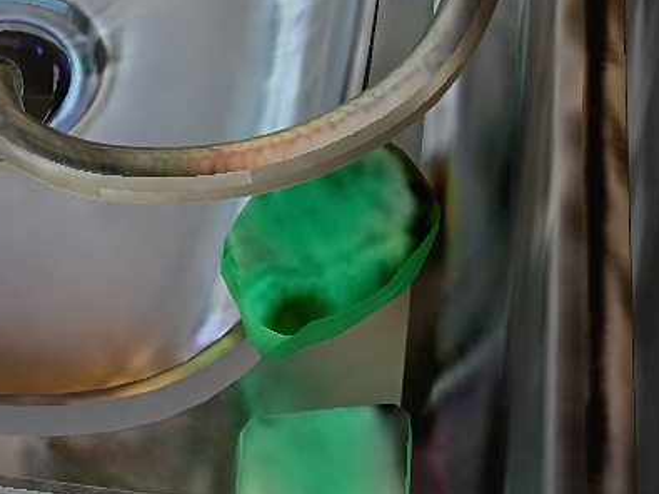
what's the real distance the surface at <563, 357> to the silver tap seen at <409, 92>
~9.0 cm.
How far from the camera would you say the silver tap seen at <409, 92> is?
~34.3 cm.
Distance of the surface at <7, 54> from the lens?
~60.8 cm.
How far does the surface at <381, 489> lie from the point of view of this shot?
~32.9 cm.
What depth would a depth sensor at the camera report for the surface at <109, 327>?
~51.2 cm.
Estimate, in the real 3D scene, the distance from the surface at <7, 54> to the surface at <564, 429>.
~41.9 cm.
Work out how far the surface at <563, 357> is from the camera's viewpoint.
~30.1 cm.
